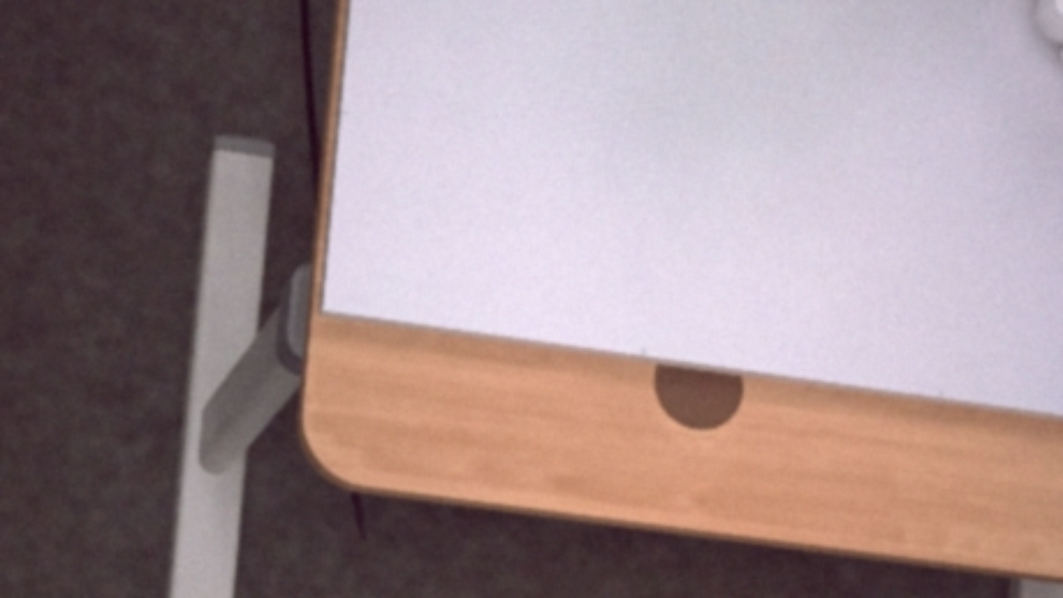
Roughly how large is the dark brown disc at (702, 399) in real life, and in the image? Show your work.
Actual size: about 5.5 cm
Endpoints: (655, 393), (739, 405)
Size in pixels = sqrt((739 - 655)^2 + (405 - 393)^2) = 85 px
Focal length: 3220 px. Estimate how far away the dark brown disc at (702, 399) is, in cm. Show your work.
Distance = focal length * actual size / size in pixels = 3220 * 5.5 / 85 = 208.4 cm
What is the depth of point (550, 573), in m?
2.630
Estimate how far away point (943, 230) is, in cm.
208.3
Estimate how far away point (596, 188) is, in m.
2.015
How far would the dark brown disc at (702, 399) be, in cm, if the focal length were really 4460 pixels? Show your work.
Distance = focal length * actual size / size in pixels = 4460 * 5.5 / 85 = 288.6 cm
